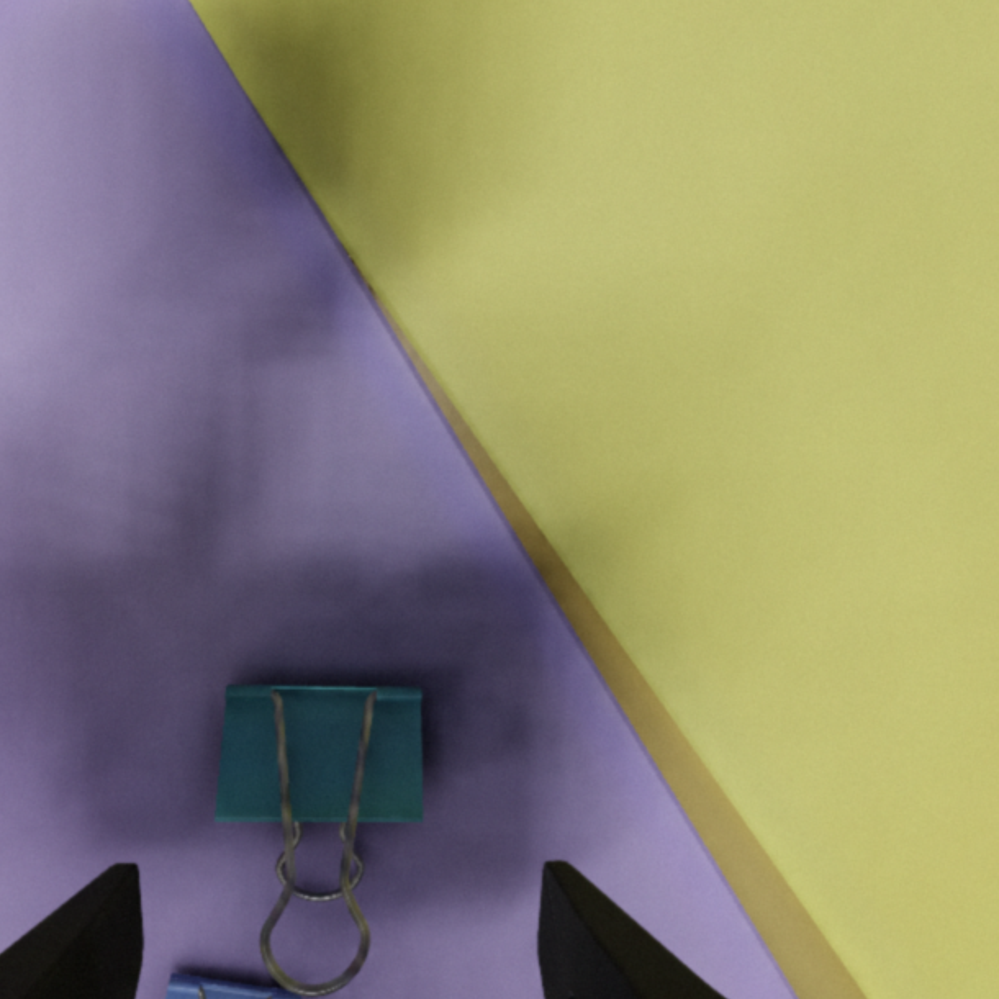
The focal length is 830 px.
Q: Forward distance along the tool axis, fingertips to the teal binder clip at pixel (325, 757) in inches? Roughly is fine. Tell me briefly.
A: 1 inch forward.
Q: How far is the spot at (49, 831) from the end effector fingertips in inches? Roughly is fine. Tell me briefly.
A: Estimated at 3 inches.
